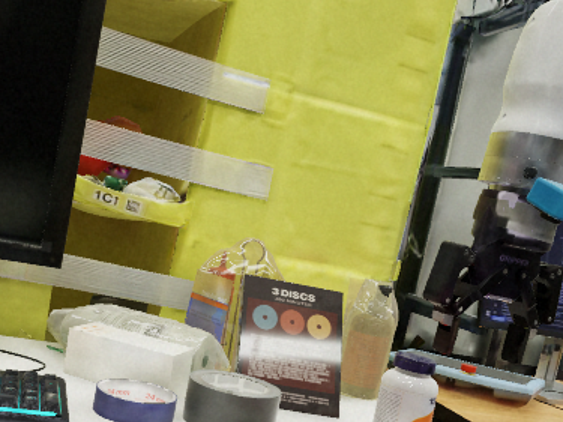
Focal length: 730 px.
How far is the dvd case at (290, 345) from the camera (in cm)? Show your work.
Physical size ~ 17.0 cm
Edges: (285, 409), (295, 284)
Apparent size = sqrt((295 - 285)**2 + (409 - 284)**2) = 125 px
Distance from the camera = focal length * physical size / apparent size = 730 * 17.0 / 125 = 99.3 cm
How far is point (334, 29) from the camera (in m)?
1.093
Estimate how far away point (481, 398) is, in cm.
139.9
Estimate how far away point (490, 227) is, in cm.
67.3
